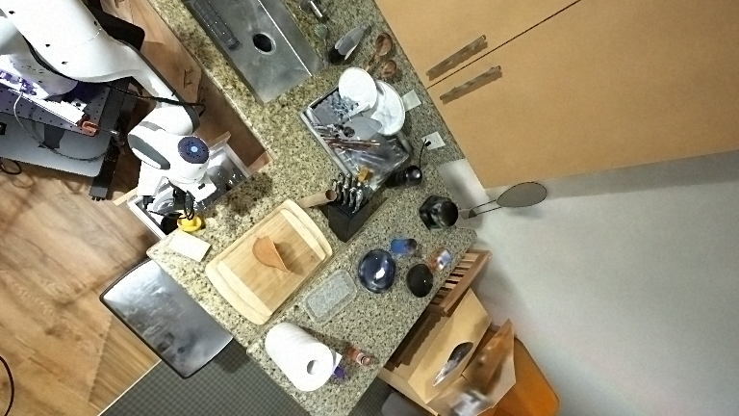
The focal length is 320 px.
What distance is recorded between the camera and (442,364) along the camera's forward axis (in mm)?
1810

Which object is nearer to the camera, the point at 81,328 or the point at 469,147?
the point at 469,147

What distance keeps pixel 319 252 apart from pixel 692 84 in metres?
1.197

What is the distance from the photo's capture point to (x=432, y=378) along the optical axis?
69.43 inches

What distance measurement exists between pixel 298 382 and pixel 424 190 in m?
1.029

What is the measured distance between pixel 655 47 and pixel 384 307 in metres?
1.204

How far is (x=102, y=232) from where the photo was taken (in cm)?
165.8

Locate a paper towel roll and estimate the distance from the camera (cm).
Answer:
(302,366), 91.3 cm

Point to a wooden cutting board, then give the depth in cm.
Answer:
(209,268), 114.1 cm

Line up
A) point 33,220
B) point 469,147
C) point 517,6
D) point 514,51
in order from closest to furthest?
point 517,6 → point 514,51 → point 469,147 → point 33,220

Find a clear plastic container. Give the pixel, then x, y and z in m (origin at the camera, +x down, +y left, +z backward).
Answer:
(338, 285), at (0.319, 0.129, -1.299)

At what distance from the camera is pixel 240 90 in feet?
4.142

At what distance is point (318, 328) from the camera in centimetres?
124.1

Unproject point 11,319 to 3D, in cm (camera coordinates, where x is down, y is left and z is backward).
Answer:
(51.5, 166.2, -146.1)

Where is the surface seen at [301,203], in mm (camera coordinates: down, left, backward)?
(-18, 287, -1331)

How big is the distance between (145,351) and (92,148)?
1191mm

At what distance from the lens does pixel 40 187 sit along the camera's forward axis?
154.8cm

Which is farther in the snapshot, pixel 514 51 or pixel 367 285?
pixel 367 285

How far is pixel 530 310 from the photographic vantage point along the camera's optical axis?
1.925 m

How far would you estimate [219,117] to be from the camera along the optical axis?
5.030 ft
